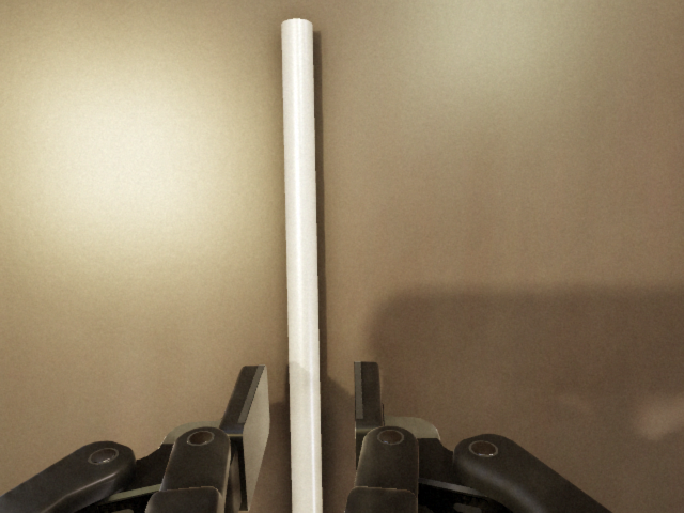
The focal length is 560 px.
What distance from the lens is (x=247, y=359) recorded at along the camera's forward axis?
187 mm

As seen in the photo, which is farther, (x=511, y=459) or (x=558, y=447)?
(x=558, y=447)

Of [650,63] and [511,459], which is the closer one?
[511,459]

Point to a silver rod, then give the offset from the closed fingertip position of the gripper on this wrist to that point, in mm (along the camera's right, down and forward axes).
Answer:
(301, 481), offset (-4, 31, 13)

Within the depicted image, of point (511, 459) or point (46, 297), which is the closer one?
point (511, 459)

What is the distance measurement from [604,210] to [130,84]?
160 millimetres

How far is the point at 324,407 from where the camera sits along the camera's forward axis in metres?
0.187

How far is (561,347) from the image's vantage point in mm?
186

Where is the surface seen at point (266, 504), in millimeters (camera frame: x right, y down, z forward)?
(-25, 83, 189)

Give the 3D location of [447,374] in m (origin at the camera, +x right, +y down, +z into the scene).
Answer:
(0.035, 0.039, 0.187)

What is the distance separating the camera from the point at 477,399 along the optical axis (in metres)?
0.187

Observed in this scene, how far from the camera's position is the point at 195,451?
0.377 ft

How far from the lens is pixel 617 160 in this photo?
18.3cm

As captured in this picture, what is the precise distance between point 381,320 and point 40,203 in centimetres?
11.9

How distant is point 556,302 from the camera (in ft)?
0.607

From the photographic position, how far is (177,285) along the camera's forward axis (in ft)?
0.612

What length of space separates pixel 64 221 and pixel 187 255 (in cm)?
4.2

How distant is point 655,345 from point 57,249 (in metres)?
0.200
